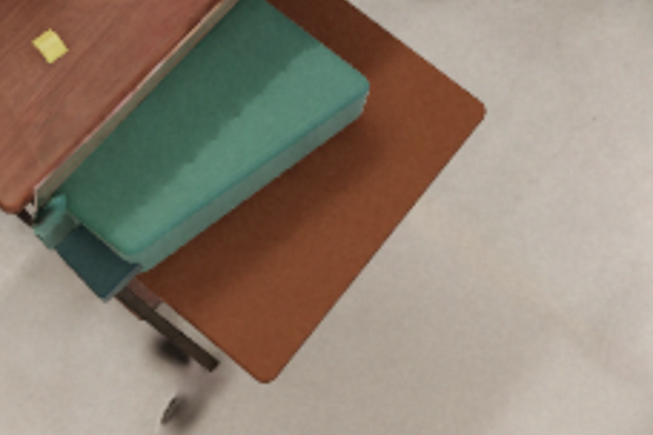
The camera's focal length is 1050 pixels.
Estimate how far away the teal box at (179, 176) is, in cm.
139.8
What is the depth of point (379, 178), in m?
1.527
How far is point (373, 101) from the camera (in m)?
1.567
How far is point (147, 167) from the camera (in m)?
1.353
